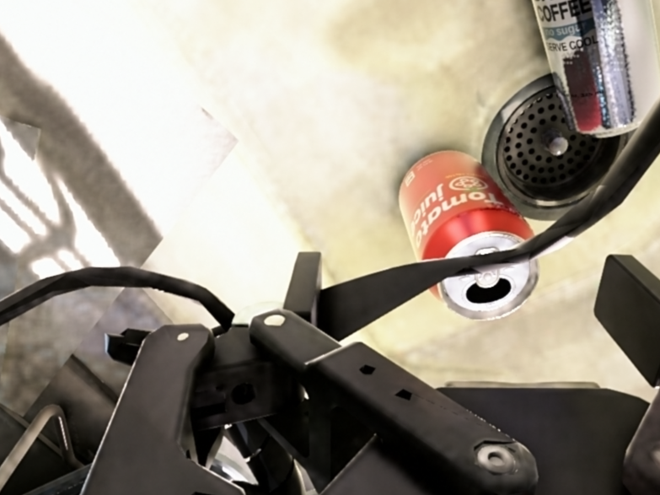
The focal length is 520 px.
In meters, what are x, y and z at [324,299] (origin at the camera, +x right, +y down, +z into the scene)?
(-0.001, 0.015, 0.148)

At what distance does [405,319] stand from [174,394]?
1.165 ft

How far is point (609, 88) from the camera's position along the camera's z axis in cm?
29.0

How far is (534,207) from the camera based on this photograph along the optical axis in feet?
1.276

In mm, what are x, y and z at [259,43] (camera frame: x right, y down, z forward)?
(-44, -127, 335)

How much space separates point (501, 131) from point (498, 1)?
0.276 feet

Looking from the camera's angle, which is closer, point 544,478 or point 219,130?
point 544,478

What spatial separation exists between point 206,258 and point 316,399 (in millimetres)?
161

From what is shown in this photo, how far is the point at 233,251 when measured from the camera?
0.913ft

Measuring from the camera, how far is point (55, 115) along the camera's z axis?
6.42 inches

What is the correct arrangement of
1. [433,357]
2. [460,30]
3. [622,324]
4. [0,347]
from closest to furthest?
1. [622,324]
2. [0,347]
3. [460,30]
4. [433,357]

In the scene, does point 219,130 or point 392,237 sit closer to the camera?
point 219,130

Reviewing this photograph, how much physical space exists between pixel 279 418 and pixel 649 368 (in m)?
0.094

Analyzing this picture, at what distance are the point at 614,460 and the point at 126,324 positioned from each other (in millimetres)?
172

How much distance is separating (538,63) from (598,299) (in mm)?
230

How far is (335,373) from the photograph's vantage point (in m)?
0.091

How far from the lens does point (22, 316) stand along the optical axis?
7.86 inches

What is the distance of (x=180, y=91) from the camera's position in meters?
0.163

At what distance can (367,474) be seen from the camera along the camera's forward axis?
78 mm

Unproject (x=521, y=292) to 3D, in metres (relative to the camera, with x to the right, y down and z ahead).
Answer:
(0.105, 0.025, 0.284)

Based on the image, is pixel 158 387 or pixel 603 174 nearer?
pixel 158 387

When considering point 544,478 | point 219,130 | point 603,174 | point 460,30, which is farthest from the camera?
point 603,174

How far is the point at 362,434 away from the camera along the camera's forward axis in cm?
10.4
